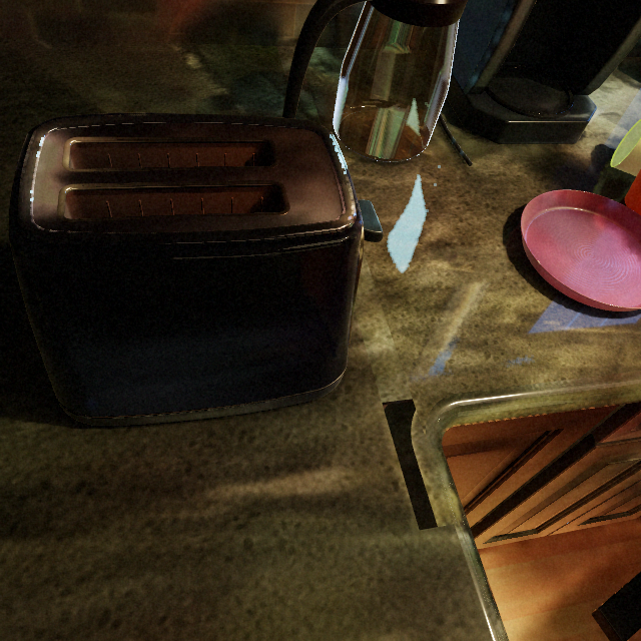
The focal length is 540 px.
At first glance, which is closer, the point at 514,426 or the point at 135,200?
the point at 135,200

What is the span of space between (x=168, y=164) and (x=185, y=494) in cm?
25.1

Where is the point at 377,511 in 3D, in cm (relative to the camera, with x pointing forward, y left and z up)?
(43.6, -4.5, -15.3)

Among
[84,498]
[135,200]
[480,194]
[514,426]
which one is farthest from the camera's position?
[480,194]

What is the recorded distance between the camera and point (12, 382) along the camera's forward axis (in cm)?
46.0

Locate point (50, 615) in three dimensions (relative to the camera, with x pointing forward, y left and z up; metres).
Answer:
(0.365, 0.181, -0.198)

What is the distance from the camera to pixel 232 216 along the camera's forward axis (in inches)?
13.89

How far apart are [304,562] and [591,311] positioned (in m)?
0.411

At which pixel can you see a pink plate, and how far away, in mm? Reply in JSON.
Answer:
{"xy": [553, 222], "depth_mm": 677}

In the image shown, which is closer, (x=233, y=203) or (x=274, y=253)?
(x=274, y=253)

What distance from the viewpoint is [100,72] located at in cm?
74.3

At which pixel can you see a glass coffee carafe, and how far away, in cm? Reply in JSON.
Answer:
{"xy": [381, 70], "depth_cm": 61.1}

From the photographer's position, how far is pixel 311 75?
81.1cm

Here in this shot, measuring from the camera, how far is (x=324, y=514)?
0.429 m

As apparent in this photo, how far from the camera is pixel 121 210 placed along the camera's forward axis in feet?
1.227

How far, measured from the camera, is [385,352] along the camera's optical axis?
0.530 metres

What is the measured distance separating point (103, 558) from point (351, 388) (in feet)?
0.787

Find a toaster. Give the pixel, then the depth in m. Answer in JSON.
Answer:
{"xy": [268, 218], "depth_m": 0.356}

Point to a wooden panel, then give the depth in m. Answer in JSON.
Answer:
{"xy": [603, 478], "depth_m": 0.910}

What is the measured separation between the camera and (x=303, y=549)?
0.411 metres

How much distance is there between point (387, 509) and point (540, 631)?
108.2 centimetres
